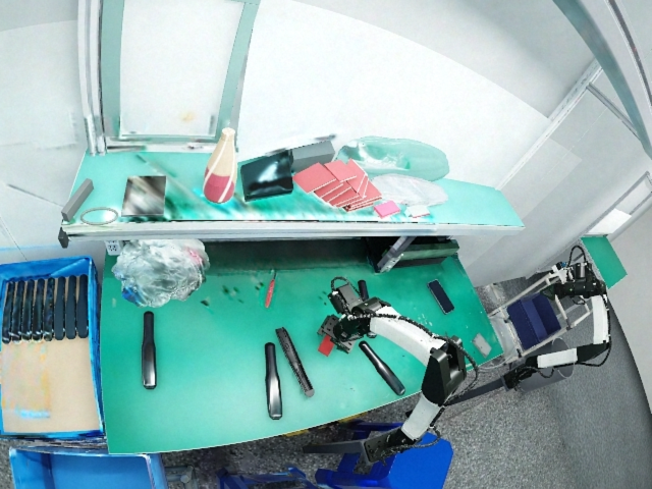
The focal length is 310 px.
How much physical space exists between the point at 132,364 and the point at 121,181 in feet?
1.61

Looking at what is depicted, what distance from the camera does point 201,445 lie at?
25.48 inches

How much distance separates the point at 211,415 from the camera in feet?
2.32

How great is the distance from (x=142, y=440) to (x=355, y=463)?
1040mm

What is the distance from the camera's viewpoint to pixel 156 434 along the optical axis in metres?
0.62

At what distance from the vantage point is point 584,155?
4.157 ft

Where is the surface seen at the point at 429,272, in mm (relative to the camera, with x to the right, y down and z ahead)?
(462, 125, 1340)

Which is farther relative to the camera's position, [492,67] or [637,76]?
[492,67]

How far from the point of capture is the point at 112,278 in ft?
2.67

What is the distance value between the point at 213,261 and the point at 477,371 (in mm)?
840

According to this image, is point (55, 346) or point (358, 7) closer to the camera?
point (358, 7)

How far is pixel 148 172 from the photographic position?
0.61 metres

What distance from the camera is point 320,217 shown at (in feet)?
2.35

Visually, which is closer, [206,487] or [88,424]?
[88,424]

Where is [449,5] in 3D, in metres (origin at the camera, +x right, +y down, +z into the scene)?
(0.290, -0.560, 0.541)

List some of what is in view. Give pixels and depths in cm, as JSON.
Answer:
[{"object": "grey-brown square", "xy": [146, 192], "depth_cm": 56.9}, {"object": "blue bin", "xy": [65, 375], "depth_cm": 64.9}, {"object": "crumpled plastic bag", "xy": [165, 268], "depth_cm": 80.9}]

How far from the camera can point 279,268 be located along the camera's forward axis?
107.5cm

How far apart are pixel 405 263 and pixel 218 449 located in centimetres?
133.4
